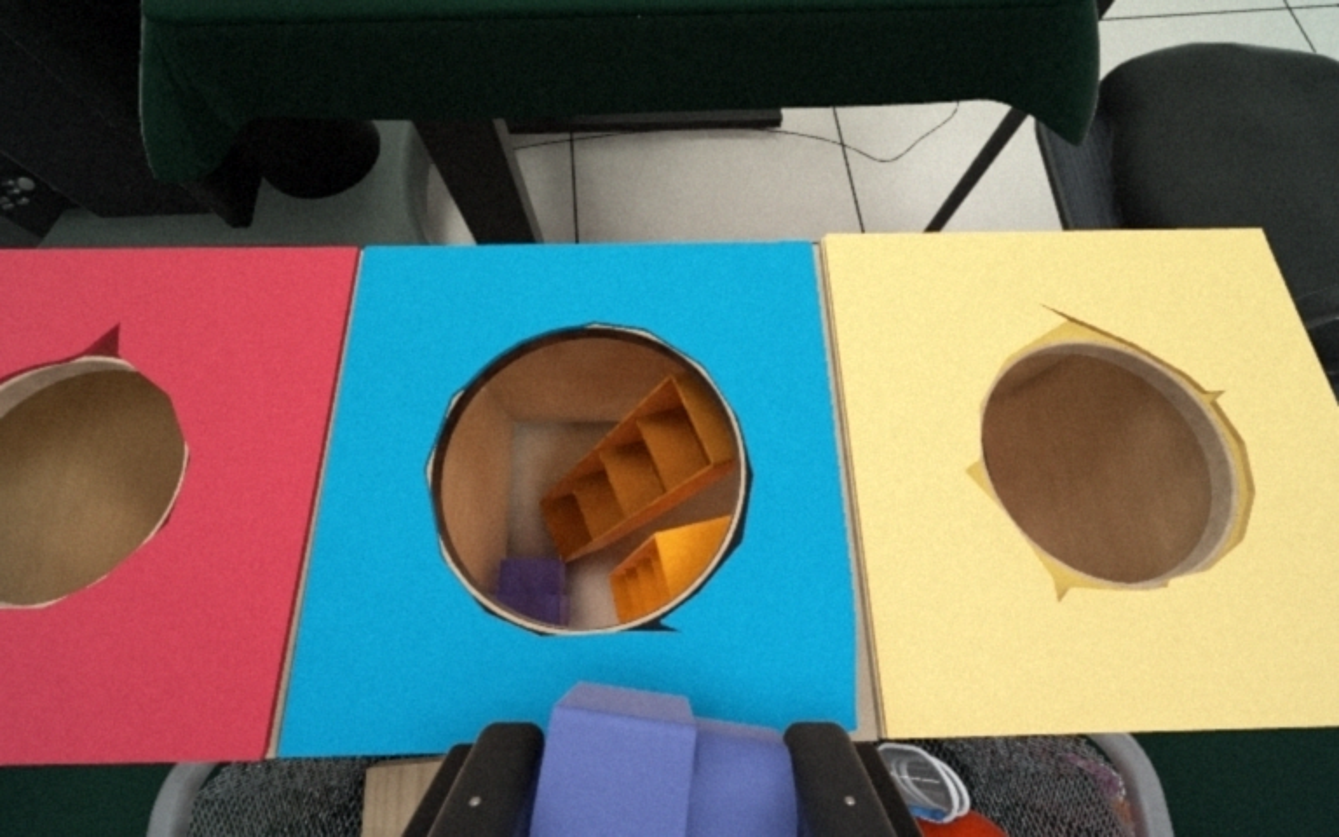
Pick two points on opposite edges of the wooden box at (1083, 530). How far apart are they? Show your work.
Physical span ≈ 12.9 cm
Edge pixels: (1075, 232), (1089, 732)
Span in the image = √((1089 − 1075)² + (732 − 232)²) = 500 px
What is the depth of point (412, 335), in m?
0.15
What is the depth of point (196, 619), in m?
0.13
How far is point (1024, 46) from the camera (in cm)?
43.6
